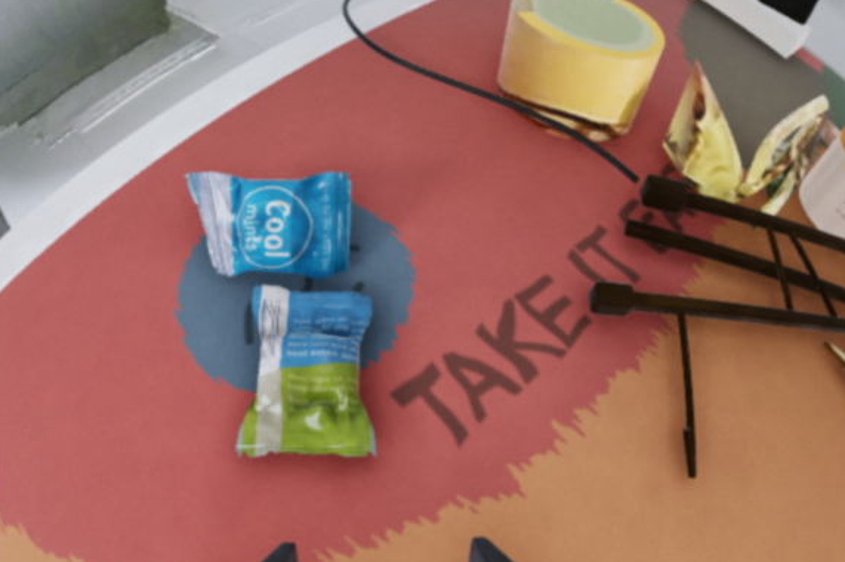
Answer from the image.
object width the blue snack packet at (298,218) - 3 centimeters
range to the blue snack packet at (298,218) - 18 centimeters
